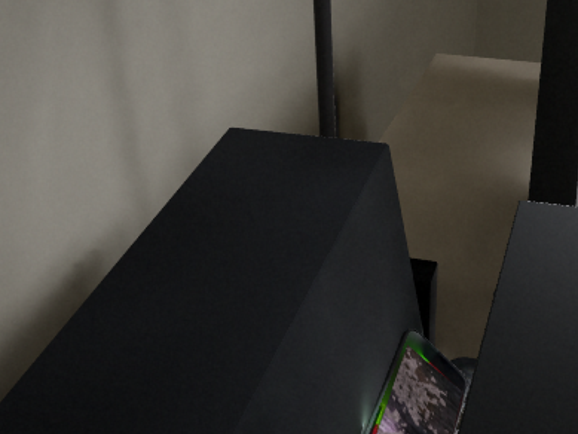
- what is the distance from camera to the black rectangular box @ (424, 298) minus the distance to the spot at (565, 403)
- 51.7 centimetres
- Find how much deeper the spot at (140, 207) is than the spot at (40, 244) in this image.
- 16.5 centimetres
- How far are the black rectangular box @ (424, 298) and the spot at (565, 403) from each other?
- 51.7 centimetres
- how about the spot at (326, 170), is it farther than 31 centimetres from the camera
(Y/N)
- Y
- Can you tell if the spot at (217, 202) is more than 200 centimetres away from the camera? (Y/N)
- N
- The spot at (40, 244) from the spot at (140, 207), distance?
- 18.0 centimetres
